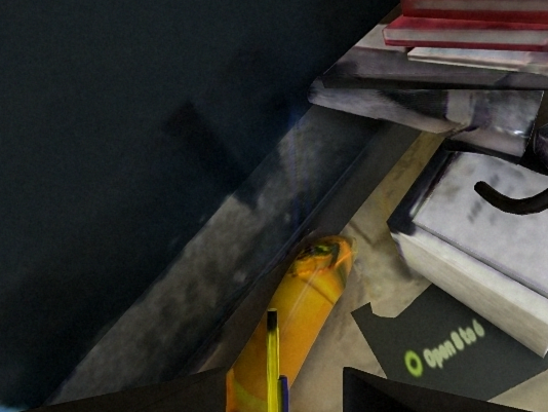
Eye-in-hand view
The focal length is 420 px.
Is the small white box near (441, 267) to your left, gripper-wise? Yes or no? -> no
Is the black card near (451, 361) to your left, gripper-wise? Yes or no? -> no
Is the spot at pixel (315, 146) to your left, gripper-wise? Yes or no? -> no
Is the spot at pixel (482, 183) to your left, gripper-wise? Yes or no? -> no
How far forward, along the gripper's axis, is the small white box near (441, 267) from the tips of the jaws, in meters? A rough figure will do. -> 0.05
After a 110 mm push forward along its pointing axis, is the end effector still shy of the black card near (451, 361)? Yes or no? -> no
